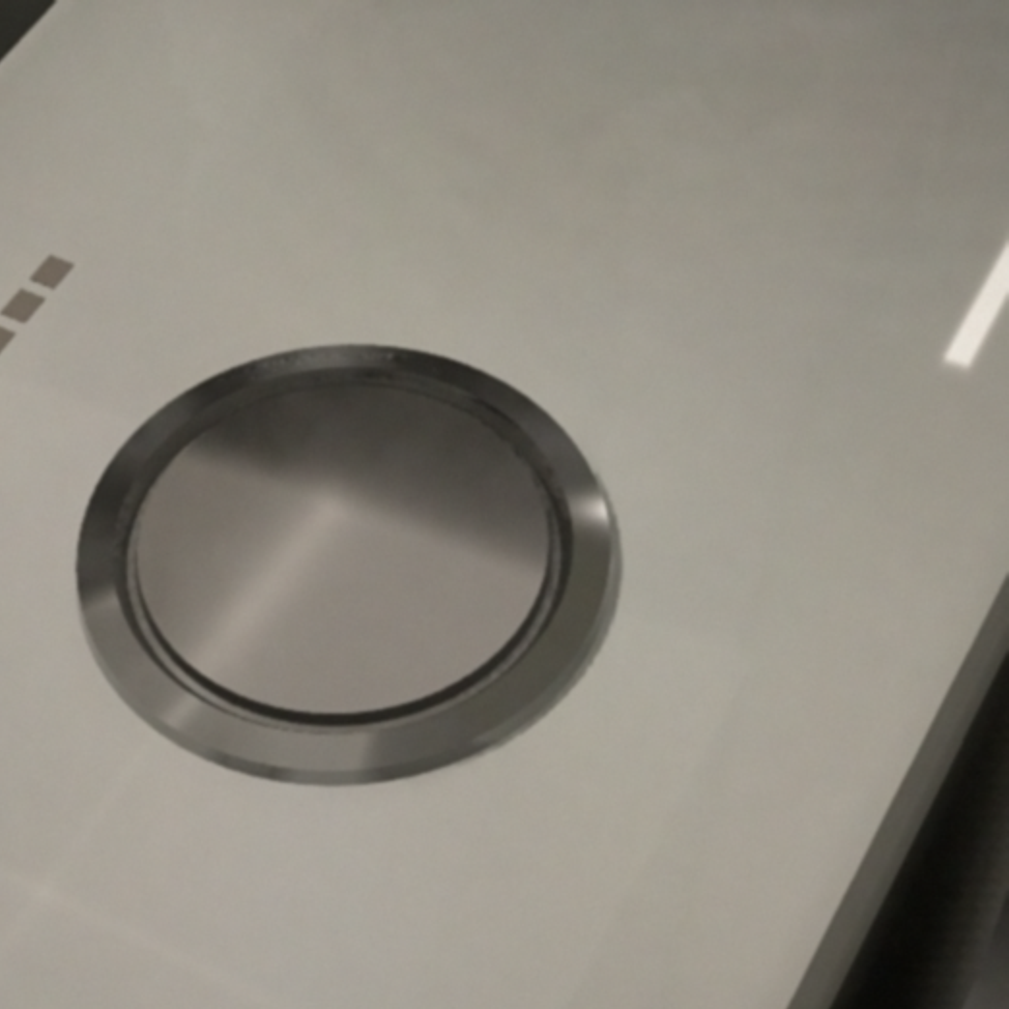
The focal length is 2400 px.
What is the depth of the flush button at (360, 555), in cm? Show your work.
Physical span ≈ 5.1 cm
Endpoints: (135, 555), (552, 555)
Span in the image = 552 - 135 = 417 px
Distance from the camera = focal length × physical span / span in the image = 2400 × 5.1 / 417 = 29.4 cm
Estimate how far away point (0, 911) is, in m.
0.268
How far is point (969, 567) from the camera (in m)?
0.290
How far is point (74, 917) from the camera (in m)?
0.267
